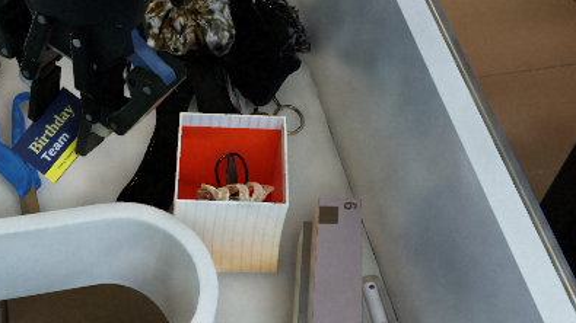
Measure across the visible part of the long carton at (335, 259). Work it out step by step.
Real span: about 3.3 cm
Endpoints: (310, 259), (361, 259)
Span in pixels = 361 - 310 = 51 px
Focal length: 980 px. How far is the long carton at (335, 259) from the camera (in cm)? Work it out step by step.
Distance = focal length * real span / span in pixels = 980 * 3.3 / 51 = 63.4 cm
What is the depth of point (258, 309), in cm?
66.8
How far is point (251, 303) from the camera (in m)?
0.670
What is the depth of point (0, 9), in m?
0.572
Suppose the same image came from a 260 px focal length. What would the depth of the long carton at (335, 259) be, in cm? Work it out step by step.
Distance = focal length * real span / span in pixels = 260 * 3.3 / 51 = 16.8 cm
